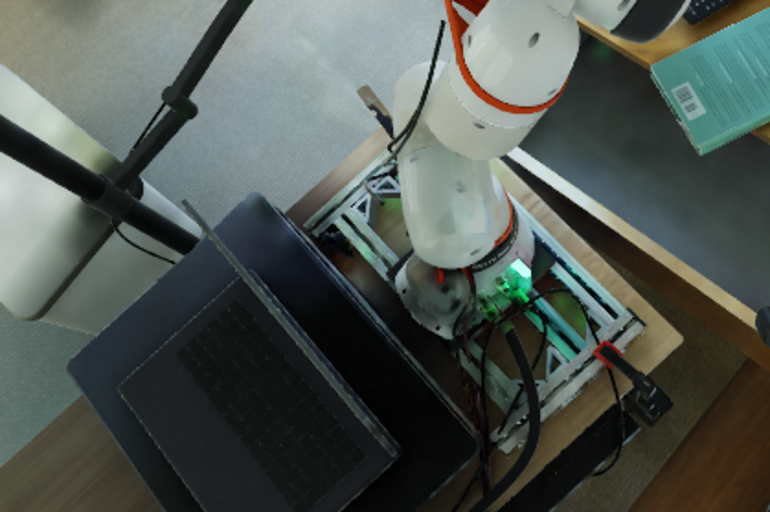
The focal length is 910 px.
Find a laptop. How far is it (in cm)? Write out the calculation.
Position in the image: (263, 391)
Edges: (157, 445), (300, 326)
Size in the image = sqrt((300 - 157)**2 + (445 - 326)**2) = 186 px
True size ~ 25.6 cm
Depth = focal length * true size / size in the image = 910 * 25.6 / 186 = 125.2 cm
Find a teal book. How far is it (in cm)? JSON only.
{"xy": [719, 85], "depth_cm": 137.9}
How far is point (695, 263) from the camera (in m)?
1.569
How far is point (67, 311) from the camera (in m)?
2.120
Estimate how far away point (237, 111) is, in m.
2.478
